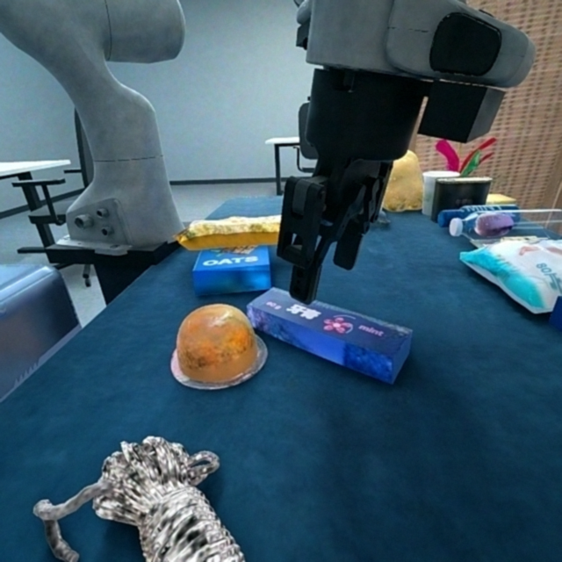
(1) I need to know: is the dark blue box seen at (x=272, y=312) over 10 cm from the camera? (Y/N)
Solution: Y
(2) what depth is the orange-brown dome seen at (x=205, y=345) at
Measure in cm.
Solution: About 27.8 cm
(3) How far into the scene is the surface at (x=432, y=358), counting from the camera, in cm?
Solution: About 30.5 cm
